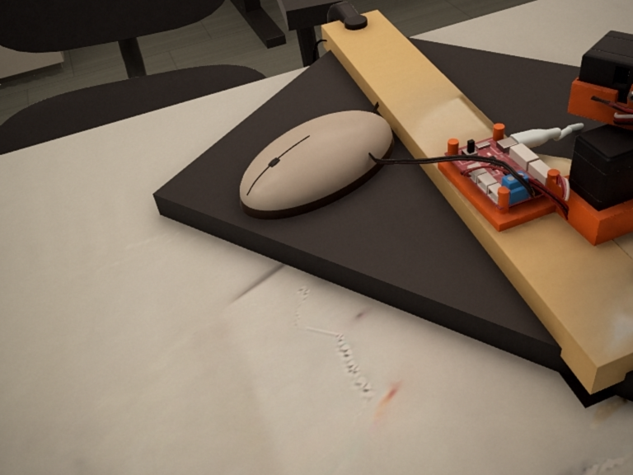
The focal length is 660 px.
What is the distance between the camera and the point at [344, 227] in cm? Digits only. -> 37.7
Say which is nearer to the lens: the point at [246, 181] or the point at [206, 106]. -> point at [246, 181]
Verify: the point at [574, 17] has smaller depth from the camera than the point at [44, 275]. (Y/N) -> N
